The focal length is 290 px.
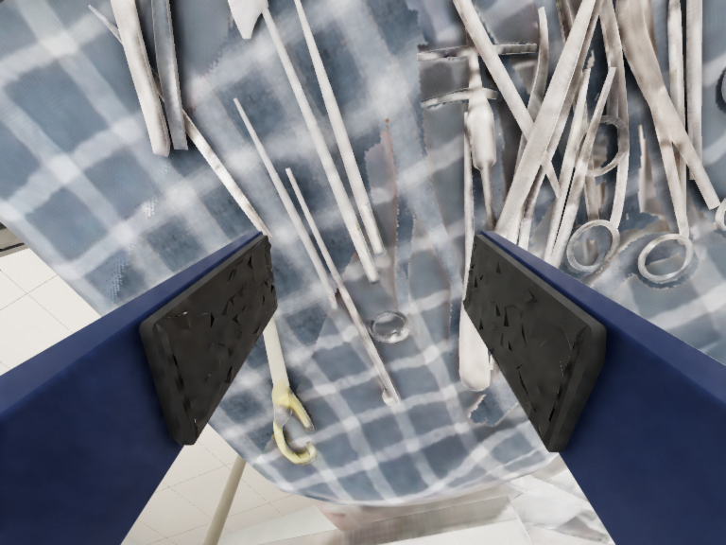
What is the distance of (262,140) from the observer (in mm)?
148

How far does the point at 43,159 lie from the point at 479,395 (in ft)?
0.973

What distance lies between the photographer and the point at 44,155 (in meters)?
0.146

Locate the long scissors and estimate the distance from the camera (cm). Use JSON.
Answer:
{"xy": [658, 100], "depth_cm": 13.7}

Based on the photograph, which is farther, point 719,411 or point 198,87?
point 198,87

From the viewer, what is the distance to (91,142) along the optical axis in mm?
147

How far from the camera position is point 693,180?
156mm

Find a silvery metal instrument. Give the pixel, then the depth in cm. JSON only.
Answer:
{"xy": [482, 112], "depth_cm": 13.5}

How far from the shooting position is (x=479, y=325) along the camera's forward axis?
79 mm

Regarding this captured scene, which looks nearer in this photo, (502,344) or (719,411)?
(719,411)

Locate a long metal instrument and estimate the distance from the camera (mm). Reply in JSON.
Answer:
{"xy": [572, 201], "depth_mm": 149}

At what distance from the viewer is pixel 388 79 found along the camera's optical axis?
0.439 ft

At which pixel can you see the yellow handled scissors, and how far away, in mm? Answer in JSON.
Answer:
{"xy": [280, 389], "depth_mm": 208}

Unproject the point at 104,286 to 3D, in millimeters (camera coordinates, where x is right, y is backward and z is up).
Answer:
(-160, -179, -8)

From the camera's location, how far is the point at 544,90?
0.442 ft

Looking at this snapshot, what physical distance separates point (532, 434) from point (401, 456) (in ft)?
0.319

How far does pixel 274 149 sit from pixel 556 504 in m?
0.402

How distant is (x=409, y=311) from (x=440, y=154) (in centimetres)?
9.6

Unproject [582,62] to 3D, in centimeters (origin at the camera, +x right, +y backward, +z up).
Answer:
(9.7, -12.8, 9.3)

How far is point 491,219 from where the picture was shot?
15.9cm

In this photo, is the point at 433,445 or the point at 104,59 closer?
the point at 104,59
